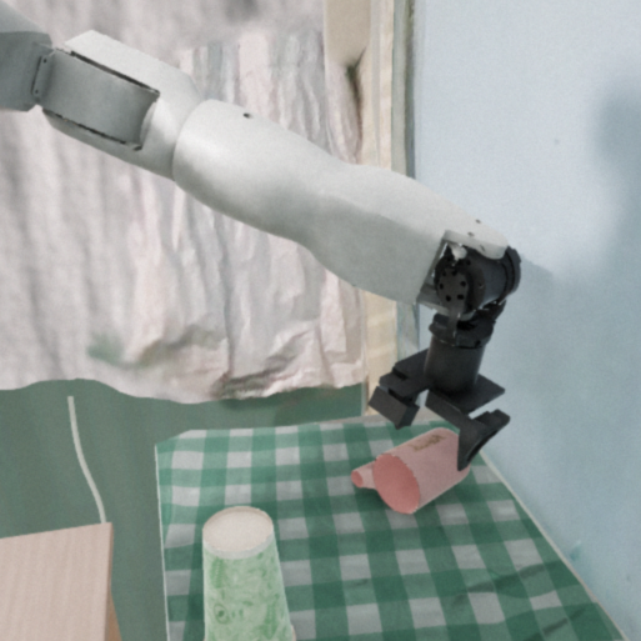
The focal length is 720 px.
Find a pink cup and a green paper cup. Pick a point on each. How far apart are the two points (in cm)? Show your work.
Pink cup: pixel (430, 472), depth ≈ 80.7 cm
Green paper cup: pixel (231, 584), depth ≈ 59.6 cm
Offset across the image ≈ 20.6 cm
Depth offset = 80.7 - 59.6 = 21.1 cm
Straight-line distance = √(offset across the image² + depth offset²) = √(20.6² + 21.1²) = 29.5 cm
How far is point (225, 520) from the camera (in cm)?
62.5
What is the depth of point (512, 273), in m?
0.694
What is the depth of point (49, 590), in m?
1.016
